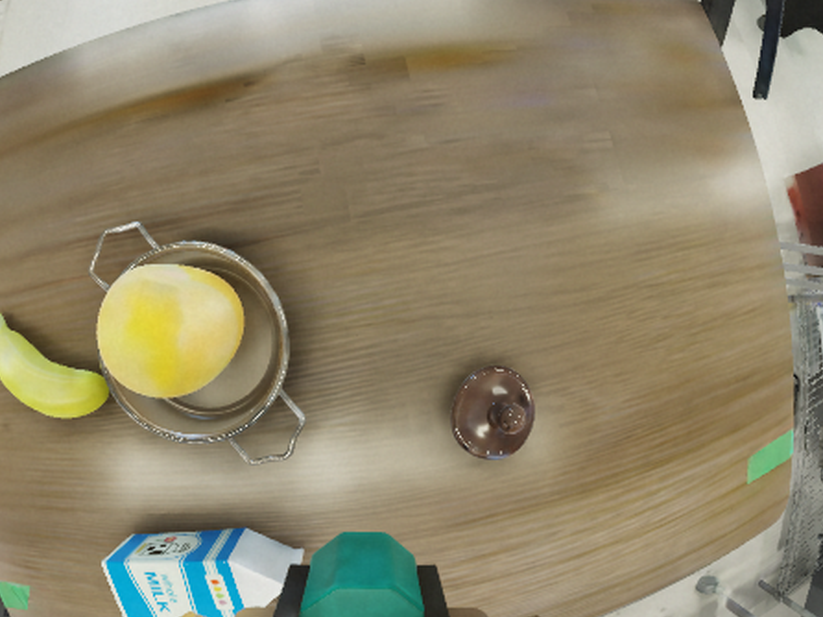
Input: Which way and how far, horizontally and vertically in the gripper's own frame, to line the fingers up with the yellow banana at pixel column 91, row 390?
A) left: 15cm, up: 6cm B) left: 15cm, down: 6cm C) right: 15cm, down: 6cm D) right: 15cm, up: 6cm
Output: A
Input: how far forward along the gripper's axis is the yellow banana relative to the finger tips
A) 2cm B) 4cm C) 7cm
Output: C
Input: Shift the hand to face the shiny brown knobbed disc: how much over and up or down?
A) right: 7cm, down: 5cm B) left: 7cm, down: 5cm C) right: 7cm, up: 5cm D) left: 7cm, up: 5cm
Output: C
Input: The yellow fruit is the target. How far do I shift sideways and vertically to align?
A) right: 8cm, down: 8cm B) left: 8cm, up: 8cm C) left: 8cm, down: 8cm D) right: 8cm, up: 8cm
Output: B
